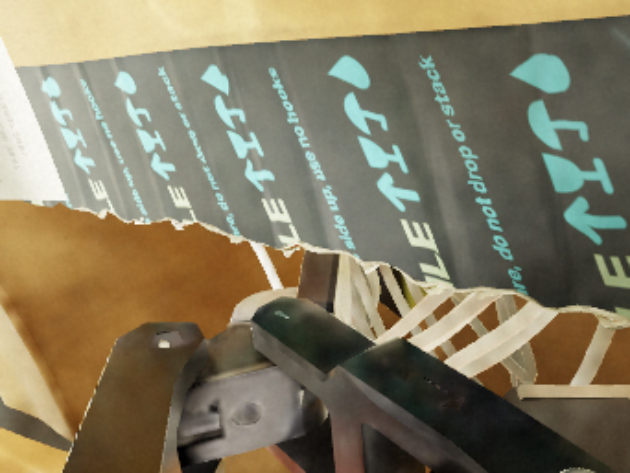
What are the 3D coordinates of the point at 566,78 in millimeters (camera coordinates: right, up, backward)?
(27, 17, -74)

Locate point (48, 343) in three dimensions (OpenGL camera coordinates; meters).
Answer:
(-0.116, -0.047, -0.322)

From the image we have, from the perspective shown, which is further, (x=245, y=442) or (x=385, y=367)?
(x=245, y=442)

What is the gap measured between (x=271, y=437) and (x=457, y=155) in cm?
5.8

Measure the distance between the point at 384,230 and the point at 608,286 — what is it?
0.037 metres

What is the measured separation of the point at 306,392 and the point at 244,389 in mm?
13

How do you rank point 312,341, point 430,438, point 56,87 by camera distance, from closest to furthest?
point 430,438
point 312,341
point 56,87

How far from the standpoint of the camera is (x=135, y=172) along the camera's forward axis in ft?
0.507

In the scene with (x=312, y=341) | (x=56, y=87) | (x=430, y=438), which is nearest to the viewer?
(x=430, y=438)

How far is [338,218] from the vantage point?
11.5 centimetres

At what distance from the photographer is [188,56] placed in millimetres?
125

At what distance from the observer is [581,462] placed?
0.245 ft

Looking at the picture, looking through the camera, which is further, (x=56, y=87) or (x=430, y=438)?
(x=56, y=87)

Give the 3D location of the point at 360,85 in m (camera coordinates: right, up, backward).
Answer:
(0.006, 0.021, -0.099)

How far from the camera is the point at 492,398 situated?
3.34 inches

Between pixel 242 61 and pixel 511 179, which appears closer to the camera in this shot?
pixel 511 179

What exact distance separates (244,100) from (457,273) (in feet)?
0.154

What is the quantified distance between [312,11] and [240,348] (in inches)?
2.17

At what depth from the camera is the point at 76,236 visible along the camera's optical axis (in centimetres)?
32.4

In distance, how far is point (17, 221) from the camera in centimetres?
30.7

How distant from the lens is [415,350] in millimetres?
96

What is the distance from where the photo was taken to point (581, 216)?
0.080m
